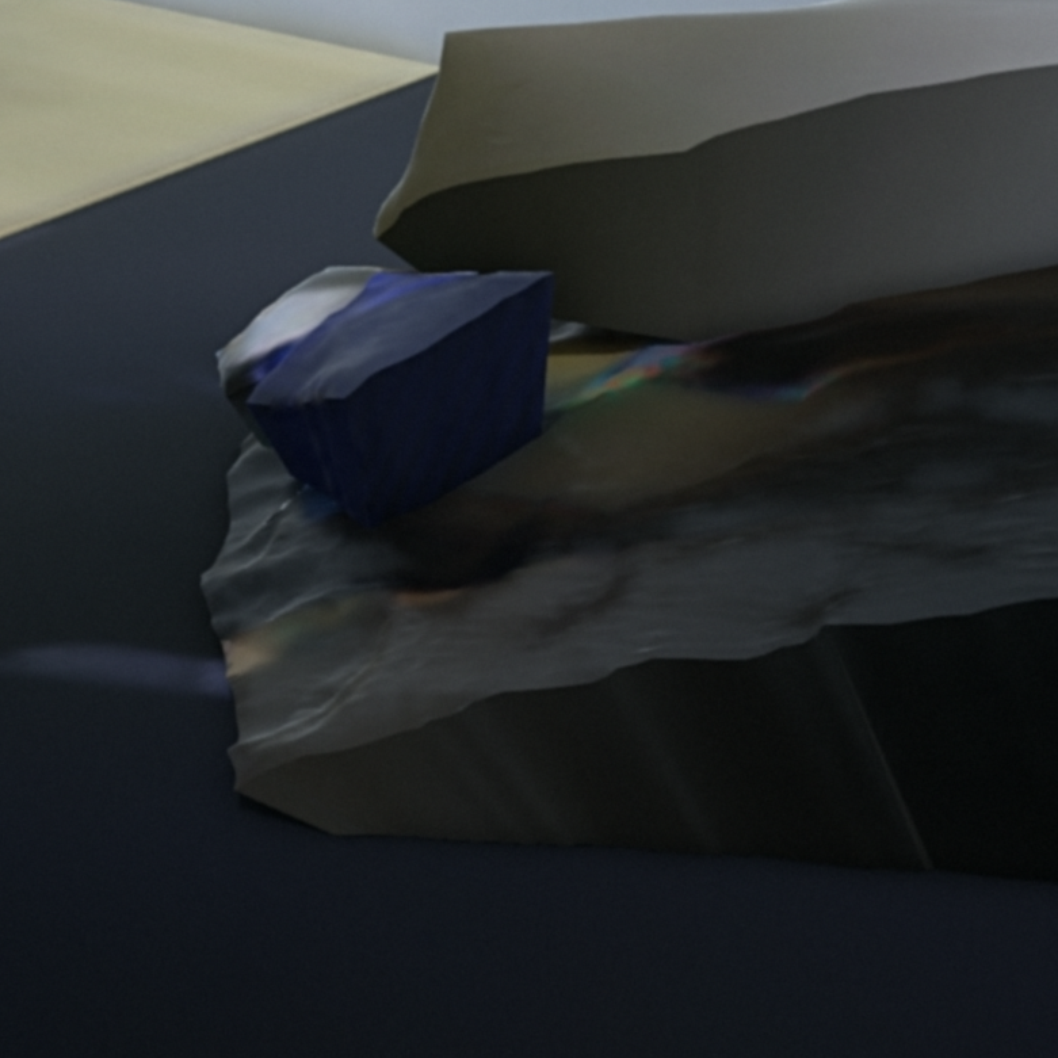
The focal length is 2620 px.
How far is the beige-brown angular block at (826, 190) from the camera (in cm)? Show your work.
Real size ≈ 6.9 cm
Edge pixels: (803, 5), (842, 307)
Apparent size = √((842 − 803)² + (307 − 5)²) = 305 px
Depth = focal length × real size / apparent size = 2620 × 6.9 / 305 = 59.3 cm
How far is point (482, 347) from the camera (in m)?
0.567
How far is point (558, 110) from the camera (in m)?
0.590
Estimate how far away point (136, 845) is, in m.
0.501
